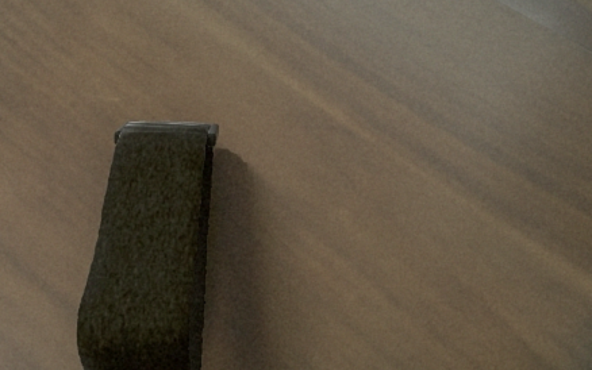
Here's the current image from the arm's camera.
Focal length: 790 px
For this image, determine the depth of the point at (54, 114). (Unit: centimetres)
Approx. 25.6cm
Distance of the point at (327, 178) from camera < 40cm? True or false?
True
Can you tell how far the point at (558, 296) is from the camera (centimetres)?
Approx. 23.1cm
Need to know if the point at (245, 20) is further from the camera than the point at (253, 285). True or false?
True
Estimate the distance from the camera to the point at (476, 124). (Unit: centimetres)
Approx. 26.3cm
